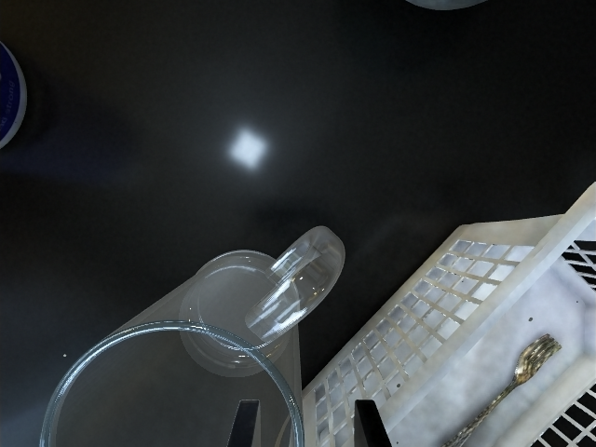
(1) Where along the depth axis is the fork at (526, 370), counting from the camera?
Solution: 247mm
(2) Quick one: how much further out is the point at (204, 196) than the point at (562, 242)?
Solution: 110mm
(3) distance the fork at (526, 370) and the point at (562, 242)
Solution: 182mm
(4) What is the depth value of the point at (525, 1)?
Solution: 241mm
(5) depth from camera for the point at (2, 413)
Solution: 243mm
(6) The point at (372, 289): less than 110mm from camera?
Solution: no
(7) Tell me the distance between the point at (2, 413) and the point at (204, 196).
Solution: 251mm
